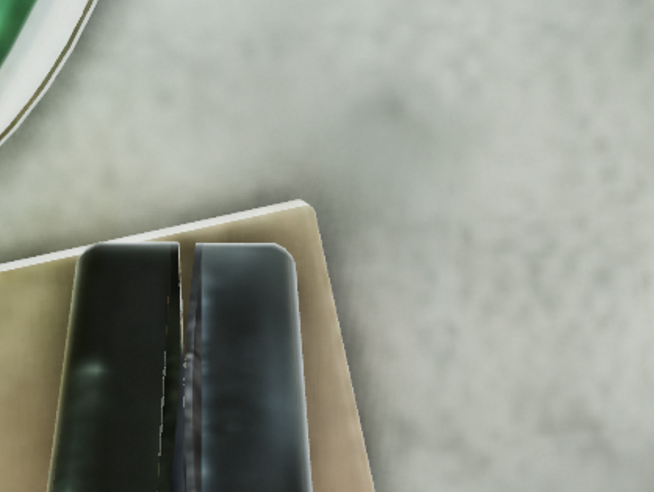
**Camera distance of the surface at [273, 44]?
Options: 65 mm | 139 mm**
139 mm

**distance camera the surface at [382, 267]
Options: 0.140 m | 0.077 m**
0.140 m

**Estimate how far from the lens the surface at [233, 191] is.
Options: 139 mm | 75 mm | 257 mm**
139 mm

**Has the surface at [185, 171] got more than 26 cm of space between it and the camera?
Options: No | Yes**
No

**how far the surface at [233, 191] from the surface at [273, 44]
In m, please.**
0.013 m.

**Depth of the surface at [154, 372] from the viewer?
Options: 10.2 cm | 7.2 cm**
10.2 cm

